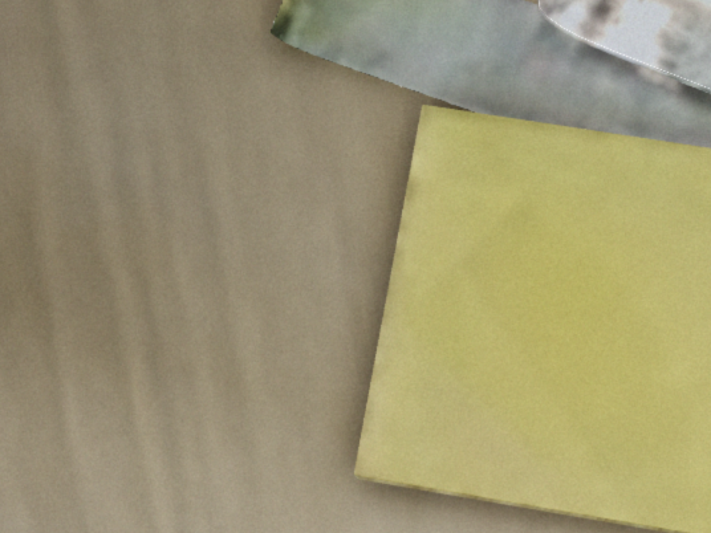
depth of the spot at (142, 203)
Tell me briefly.
The camera is separated from the spot at (142, 203) by 15.2 in.

How far does the spot at (135, 142) lie from the point of view of this shot? Tell me briefly.
The camera sees the spot at (135, 142) at a depth of 15.3 in.

How far from the camera would you say the spot at (317, 134) is? Tell me briefly.
Relative to the camera, the spot at (317, 134) sits at a depth of 15.1 in.

From the camera, how far is the spot at (665, 341)? Tell me briefly.
In camera coordinates, the spot at (665, 341) has a depth of 14.4 in.

How much distance separates the camera from the spot at (183, 184)? Tell me briefly.
The spot at (183, 184) appears at a camera distance of 15.2 in.

Distance from the spot at (135, 142) to the spot at (670, 466)? Tell me briefly.
As the crow flies, the spot at (670, 466) to the spot at (135, 142) is 4.1 in.

What's the camera's distance to the spot at (313, 320)? Tell me briefly.
From the viewpoint of this photo, the spot at (313, 320) is 14.9 in away.

How far away does the spot at (670, 466) sit from the point where this was shot? Tell me briefly.
The spot at (670, 466) appears at a camera distance of 14.2 in.

